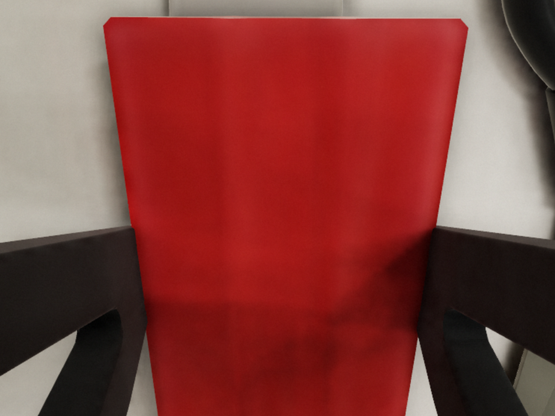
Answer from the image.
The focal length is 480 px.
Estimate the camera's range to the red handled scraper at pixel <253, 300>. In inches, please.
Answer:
2.9 inches, roughly.
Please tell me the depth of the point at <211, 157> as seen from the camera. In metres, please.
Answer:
Around 0.064 metres.
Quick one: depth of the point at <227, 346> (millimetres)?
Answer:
Depth: 77 millimetres.
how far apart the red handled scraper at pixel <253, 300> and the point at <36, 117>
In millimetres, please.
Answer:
I'd say 45 millimetres.
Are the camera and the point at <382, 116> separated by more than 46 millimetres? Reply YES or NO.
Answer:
YES
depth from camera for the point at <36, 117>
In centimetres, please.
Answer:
7.6 centimetres, roughly.
